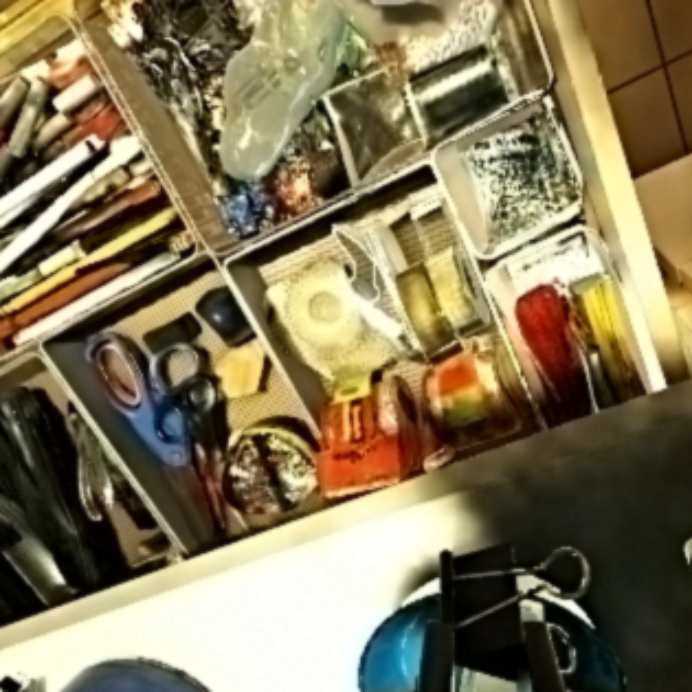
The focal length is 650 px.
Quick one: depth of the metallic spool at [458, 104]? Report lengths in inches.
15.1 in.

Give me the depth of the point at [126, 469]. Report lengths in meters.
0.516 m.

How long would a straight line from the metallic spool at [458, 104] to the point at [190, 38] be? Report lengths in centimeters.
16.4 cm.

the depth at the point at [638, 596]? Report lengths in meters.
0.274 m.

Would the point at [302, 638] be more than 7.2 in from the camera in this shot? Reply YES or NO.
YES.

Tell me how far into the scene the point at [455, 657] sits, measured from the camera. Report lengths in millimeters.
139 mm.

